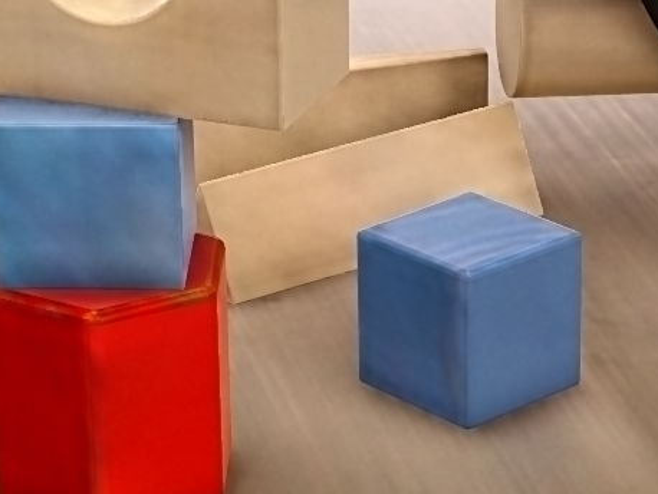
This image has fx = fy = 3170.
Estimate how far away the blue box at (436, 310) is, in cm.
56.9
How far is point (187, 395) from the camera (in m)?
0.52
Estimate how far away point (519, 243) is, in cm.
55.5
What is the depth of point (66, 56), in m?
0.51
